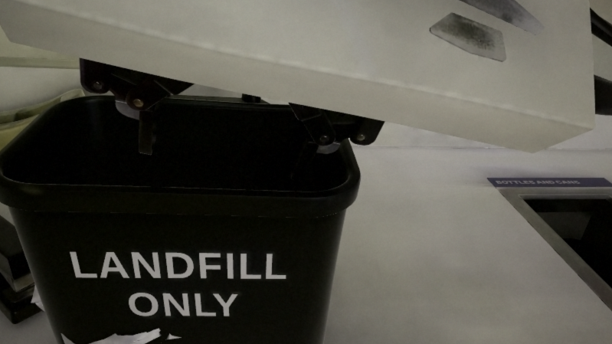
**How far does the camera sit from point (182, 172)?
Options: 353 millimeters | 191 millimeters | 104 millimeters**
353 millimeters

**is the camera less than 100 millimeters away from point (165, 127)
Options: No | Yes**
No

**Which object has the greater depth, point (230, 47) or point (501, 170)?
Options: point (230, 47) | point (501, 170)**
point (501, 170)

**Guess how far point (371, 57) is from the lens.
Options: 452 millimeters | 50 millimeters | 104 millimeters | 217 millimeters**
104 millimeters

